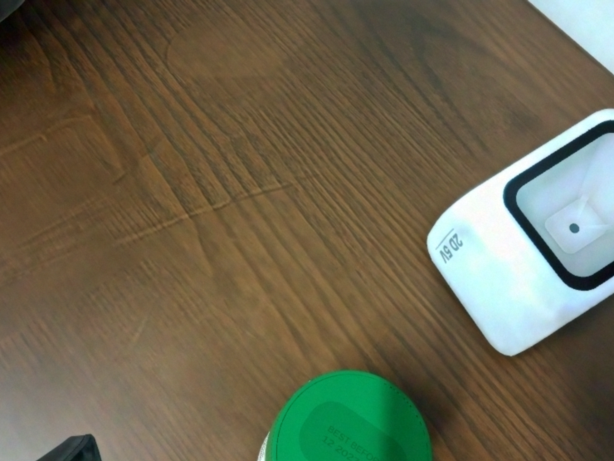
Determine the axial distance between the fingertips and the surface at [572, 445].
(A) 37 centimeters
(B) 20 centimeters
=> B
Give the horizontal offset in the image from the fingertips to the surface at [406, 399].
(A) right 3 centimeters
(B) left 3 centimeters
=> A
How deep is the surface at [406, 399] relative to the fingertips, in the gripper's pointing direction?
(A) 14 centimeters
(B) 25 centimeters
(C) 46 centimeters
=> A
my fingertips and the surface at [21, 438]: how far apart?
(A) 15 centimeters
(B) 49 centimeters
(C) 28 centimeters
(D) 9 centimeters
=> C
How far to the side of the end effector does the surface at [572, 445] lie?
(A) right 13 centimeters
(B) left 13 centimeters
=> A
